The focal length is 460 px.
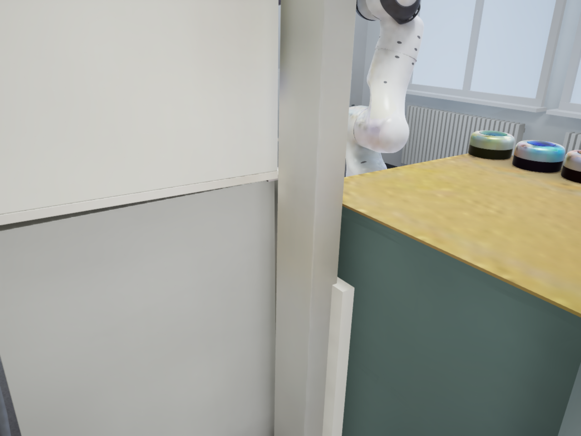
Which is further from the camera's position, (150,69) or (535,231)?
(535,231)

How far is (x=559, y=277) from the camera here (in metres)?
0.41

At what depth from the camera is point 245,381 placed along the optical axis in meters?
0.68

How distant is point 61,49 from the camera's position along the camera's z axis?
0.40 metres

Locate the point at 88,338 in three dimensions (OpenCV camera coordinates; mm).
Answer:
(-224, 133, 514)

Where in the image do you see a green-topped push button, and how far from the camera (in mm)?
[484,146], 780 mm

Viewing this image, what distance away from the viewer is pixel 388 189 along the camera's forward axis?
62.4 centimetres

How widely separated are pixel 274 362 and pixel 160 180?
0.35 meters

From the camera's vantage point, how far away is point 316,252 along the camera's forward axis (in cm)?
54.5

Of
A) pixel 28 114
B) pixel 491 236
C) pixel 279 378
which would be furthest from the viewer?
pixel 279 378

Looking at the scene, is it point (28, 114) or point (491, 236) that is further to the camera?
point (491, 236)

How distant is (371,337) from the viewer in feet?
1.89

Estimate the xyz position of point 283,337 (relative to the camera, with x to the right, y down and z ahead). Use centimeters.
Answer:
(-1.0, 16.4, 64.1)

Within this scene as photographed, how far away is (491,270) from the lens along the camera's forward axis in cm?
41.5

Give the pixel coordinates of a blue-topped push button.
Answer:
(550, 163)

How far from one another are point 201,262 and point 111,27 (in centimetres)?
27.7

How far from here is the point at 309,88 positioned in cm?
48.8

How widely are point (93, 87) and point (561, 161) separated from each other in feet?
2.17

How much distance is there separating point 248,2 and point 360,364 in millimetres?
455
